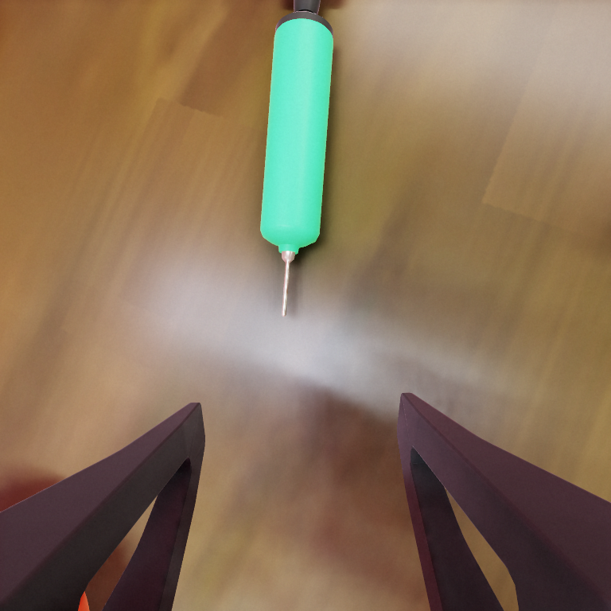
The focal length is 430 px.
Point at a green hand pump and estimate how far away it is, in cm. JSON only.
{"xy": [295, 135], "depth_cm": 19.7}
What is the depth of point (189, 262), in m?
0.23
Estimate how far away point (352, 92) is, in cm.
22.6
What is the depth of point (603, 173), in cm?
20.4
